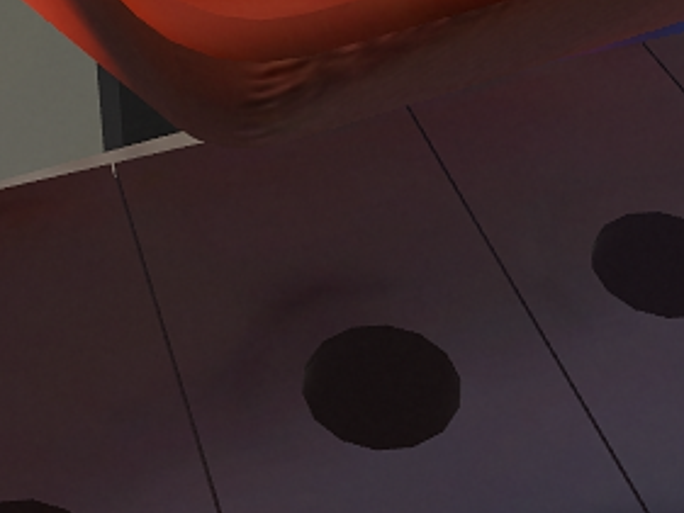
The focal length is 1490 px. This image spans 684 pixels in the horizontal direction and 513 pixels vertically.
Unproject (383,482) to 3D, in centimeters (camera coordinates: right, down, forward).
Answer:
(0.5, 2.5, 16.5)

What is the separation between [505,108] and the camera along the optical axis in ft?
0.689

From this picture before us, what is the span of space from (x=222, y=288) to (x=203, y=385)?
1.5cm

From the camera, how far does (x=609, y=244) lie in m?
0.199

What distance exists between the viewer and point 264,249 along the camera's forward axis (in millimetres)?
188

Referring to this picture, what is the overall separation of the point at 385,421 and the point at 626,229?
0.136 feet

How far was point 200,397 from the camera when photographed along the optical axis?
0.563ft

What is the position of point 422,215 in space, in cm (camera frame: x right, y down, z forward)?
(1.0, -0.5, 19.4)

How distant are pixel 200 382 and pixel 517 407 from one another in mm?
37

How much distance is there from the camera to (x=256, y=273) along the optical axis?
0.608 ft

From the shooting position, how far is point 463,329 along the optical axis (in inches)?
7.13

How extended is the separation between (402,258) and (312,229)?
0.040 ft

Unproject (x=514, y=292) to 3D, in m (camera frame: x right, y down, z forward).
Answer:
(0.022, 0.005, 0.186)

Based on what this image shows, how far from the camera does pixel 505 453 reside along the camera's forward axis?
0.552ft

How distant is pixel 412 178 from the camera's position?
0.653 ft

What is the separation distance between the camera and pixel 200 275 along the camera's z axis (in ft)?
0.606
